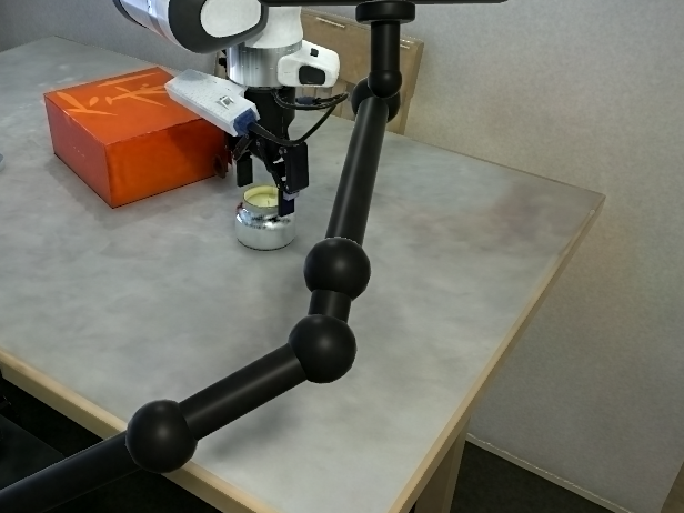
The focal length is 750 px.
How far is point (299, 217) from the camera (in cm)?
105.9
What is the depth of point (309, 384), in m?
0.79
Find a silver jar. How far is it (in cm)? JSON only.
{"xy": [262, 199], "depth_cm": 100.5}
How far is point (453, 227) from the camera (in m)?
1.05
